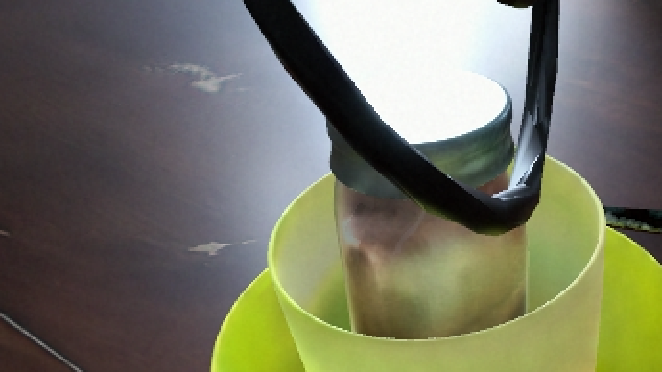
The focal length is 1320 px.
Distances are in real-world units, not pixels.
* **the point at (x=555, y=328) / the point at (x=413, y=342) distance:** 0.031 meters.
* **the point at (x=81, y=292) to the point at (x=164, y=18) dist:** 0.206 meters.
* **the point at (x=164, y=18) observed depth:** 0.621 meters.
